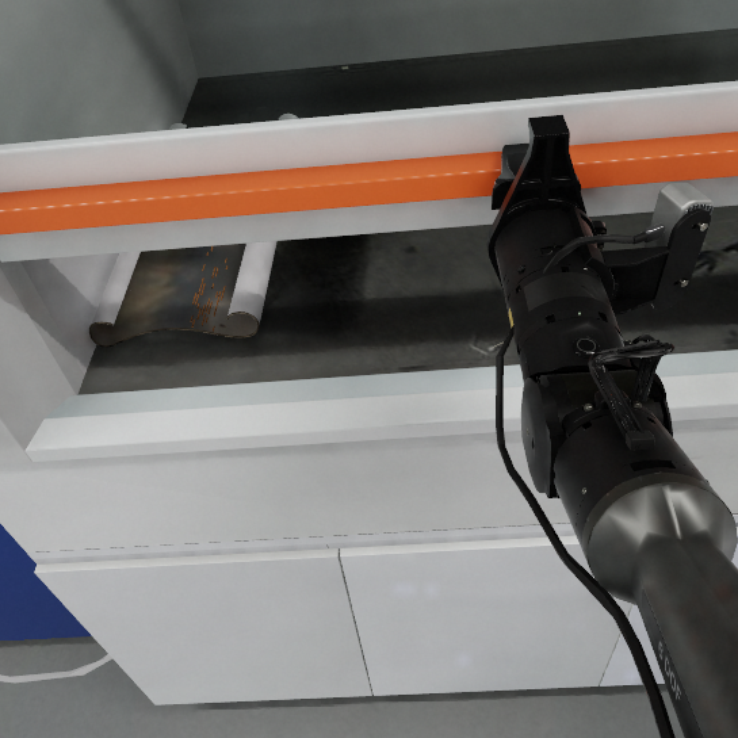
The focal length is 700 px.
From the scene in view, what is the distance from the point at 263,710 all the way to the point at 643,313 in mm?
1026

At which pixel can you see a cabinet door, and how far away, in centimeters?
(215, 637), 103.1 centimeters

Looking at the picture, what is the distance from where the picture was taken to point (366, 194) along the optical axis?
19.70 inches

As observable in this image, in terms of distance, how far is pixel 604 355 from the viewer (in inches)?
12.15

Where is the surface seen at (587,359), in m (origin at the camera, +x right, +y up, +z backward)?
(0.110, 0.005, -0.356)

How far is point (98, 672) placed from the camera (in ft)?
4.605

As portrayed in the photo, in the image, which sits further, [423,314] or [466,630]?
[466,630]

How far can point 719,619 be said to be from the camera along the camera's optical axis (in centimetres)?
22.2

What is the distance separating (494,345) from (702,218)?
0.336m

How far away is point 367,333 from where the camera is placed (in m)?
0.748

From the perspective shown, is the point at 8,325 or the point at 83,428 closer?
the point at 8,325

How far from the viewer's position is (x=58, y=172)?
513mm

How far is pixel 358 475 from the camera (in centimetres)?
74.8

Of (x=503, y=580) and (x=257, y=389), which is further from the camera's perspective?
(x=503, y=580)

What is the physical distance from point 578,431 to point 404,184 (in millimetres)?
250

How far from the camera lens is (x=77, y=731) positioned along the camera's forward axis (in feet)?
4.383

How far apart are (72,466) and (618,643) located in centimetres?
81.2

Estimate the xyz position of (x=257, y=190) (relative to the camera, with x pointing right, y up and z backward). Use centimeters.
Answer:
(-8.0, 12.9, -49.9)
